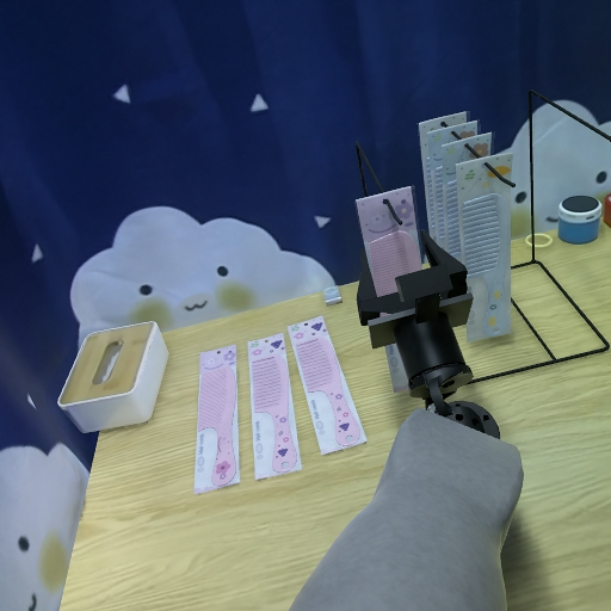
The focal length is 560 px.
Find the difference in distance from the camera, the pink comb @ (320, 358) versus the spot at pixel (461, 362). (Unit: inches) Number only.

11.5

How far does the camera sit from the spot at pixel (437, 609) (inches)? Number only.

9.4

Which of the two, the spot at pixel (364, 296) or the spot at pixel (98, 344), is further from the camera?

spot at pixel (98, 344)

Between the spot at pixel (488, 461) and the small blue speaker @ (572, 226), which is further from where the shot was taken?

small blue speaker @ (572, 226)

